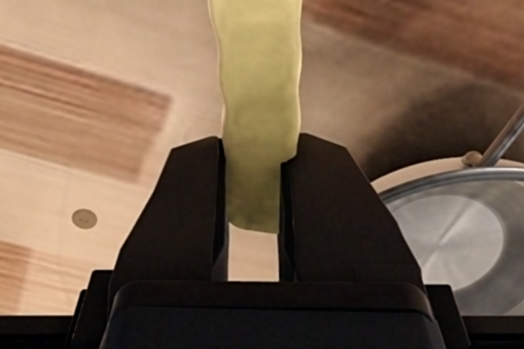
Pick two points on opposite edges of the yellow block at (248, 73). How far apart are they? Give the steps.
Physical span ~ 1.3 cm
Edge pixels: (217, 73), (300, 73)
Span in the image = 300 - 217 = 83 px
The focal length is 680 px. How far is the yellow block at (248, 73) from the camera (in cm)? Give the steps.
Depth = focal length * physical span / span in the image = 680 * 1.3 / 83 = 10.7 cm
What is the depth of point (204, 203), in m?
0.104
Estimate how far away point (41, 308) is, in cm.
20.6
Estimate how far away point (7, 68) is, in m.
0.167
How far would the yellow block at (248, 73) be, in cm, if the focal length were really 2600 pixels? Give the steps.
Depth = focal length * physical span / span in the image = 2600 * 1.3 / 83 = 40.7 cm
